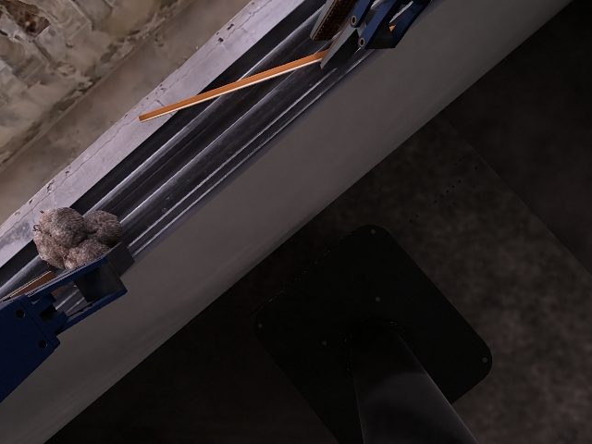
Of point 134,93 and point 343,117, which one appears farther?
point 134,93

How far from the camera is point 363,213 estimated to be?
4.399 feet

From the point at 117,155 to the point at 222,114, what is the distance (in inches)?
4.88

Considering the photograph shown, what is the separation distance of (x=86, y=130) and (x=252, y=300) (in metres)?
1.02

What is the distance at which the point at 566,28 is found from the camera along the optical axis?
4.270ft

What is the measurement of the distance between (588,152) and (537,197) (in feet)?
0.81

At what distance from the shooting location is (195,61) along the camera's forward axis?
1.207 ft

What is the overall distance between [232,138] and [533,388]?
147.1 cm

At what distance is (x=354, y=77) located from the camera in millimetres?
346

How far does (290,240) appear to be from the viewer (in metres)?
1.36

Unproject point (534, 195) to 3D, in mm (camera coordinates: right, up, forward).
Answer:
(897, 99, 1281)

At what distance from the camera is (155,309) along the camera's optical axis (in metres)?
0.65

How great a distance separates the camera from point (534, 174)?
4.217ft

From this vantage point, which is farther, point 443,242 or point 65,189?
point 443,242

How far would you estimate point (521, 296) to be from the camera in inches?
49.86

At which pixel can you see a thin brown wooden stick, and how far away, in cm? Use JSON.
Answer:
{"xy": [230, 89], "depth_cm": 32.0}

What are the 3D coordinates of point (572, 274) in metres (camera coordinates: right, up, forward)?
(1.016, -0.192, 1.253)

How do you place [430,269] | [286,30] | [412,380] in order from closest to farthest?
[286,30], [412,380], [430,269]
